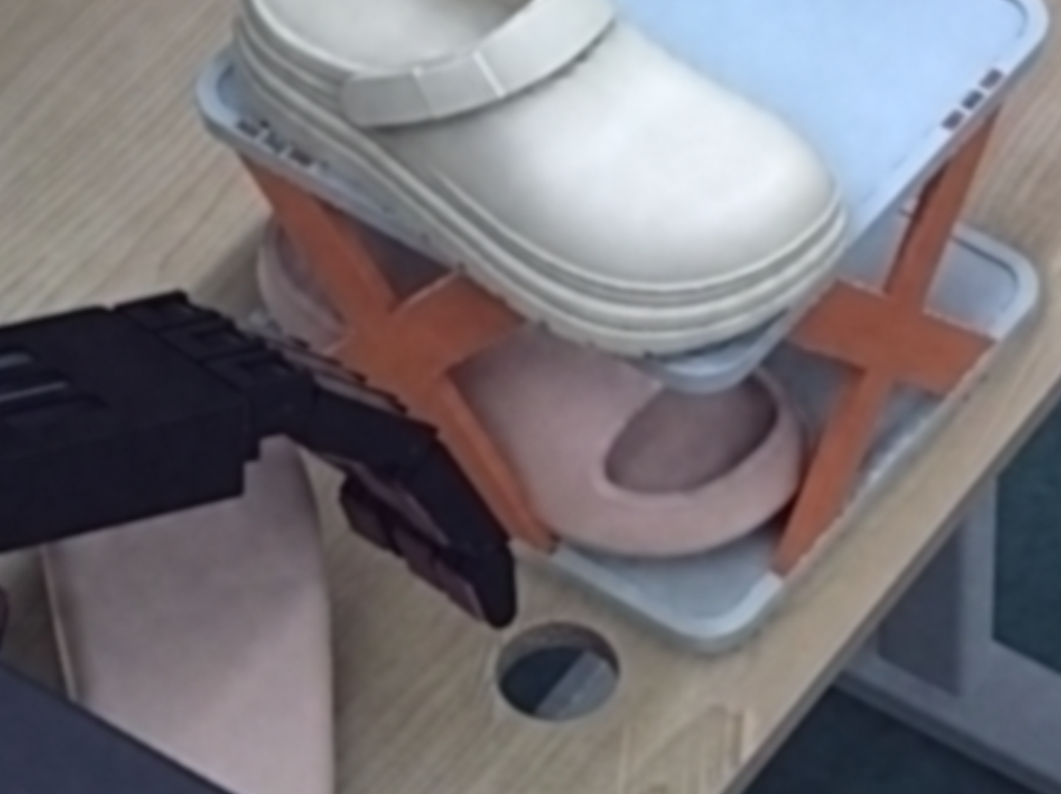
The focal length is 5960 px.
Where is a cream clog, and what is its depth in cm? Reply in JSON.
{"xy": [387, 47], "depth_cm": 230.4}
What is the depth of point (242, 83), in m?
2.314
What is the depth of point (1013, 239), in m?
2.500
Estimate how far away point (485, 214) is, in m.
2.234
